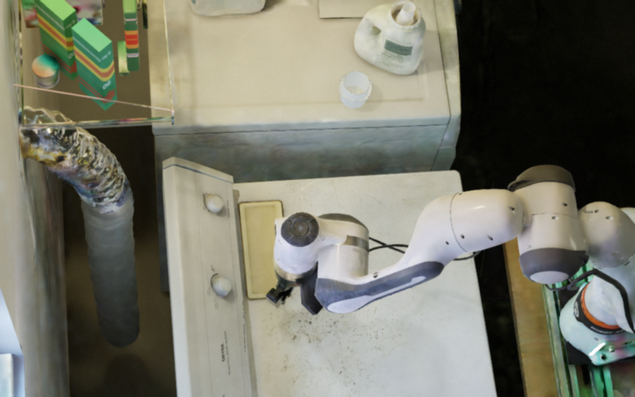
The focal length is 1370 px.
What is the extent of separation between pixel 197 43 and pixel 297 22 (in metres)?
0.23

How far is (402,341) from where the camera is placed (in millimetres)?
2874

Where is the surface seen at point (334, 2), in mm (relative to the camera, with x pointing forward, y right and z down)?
(3093, 38, -440)

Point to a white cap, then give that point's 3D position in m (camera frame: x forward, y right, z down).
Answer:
[359, 90], at (3.012, 0.092, -0.237)

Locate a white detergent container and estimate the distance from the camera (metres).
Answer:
[382, 48], 2.967 metres

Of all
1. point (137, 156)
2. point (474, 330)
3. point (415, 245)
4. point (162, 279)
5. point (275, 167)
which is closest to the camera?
point (415, 245)

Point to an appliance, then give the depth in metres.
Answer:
[446,34], 3.091 metres

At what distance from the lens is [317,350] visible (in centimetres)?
285.0

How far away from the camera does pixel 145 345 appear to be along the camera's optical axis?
3797 mm

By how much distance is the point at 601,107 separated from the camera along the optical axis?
4.21 meters

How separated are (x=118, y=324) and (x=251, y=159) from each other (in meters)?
0.57

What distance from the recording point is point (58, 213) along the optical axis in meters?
3.72

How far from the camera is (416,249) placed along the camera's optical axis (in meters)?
2.48

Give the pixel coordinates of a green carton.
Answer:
[90,61]

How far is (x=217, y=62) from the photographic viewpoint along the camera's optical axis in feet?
9.87

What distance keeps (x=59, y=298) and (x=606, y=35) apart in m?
1.92

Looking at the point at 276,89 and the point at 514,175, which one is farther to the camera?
the point at 514,175

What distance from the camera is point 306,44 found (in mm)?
3049

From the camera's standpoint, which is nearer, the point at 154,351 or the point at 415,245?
the point at 415,245

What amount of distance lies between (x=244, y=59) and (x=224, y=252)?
0.46 m

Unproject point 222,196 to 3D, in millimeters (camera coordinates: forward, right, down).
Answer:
(2887, -199, -5)
